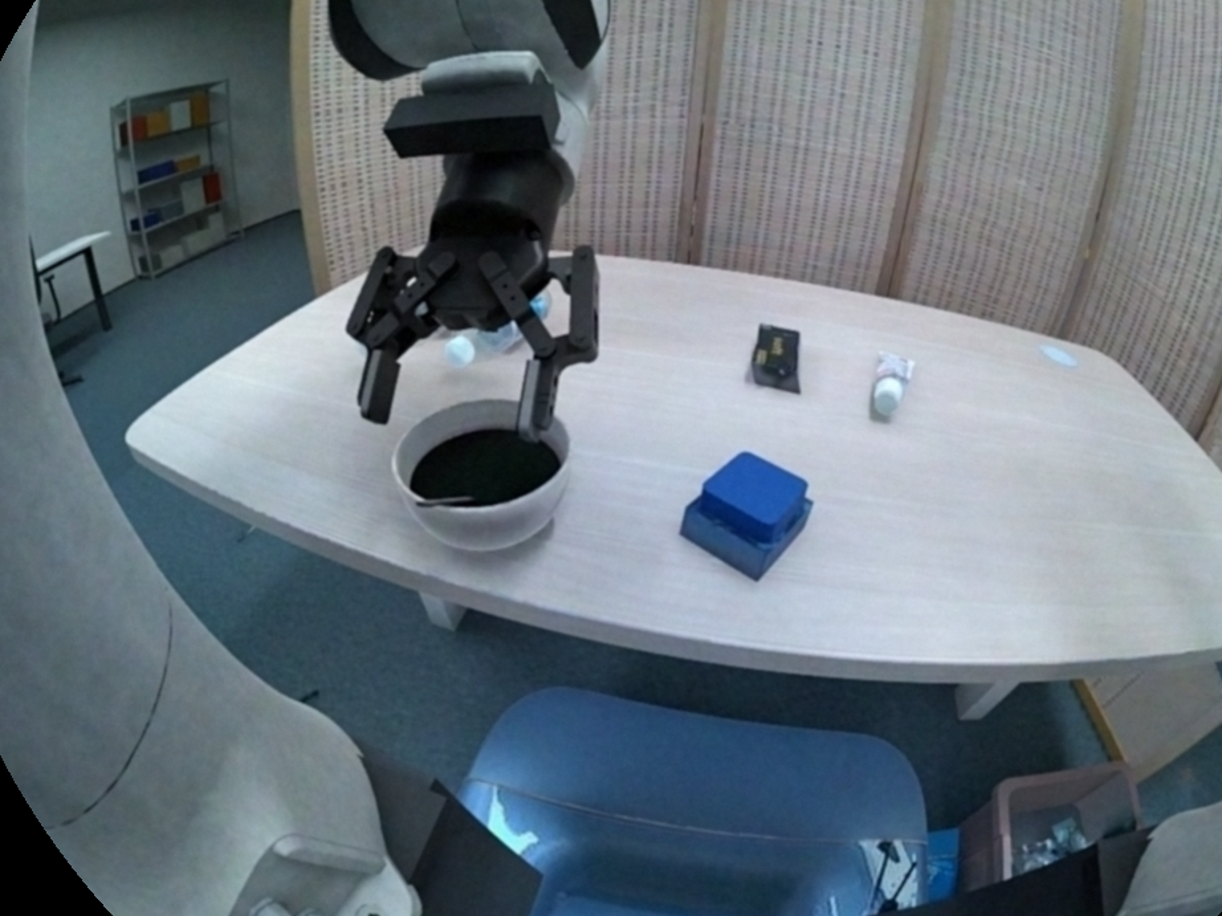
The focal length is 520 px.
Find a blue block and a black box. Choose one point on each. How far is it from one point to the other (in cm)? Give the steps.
Blue block: pixel (750, 497), depth ≈ 32.1 cm
Black box: pixel (785, 343), depth ≈ 56.4 cm
Offset in the image plane ≈ 15.1 cm
Depth offset = 56.4 - 32.1 = 24.3 cm
Total distance = sqrt(offset in the image plane^2 + depth offset^2) = sqrt(15.1^2 + 24.3^2) = 28.6 cm
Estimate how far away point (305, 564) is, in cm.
104.3
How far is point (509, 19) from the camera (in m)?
0.222
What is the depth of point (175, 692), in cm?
7.8
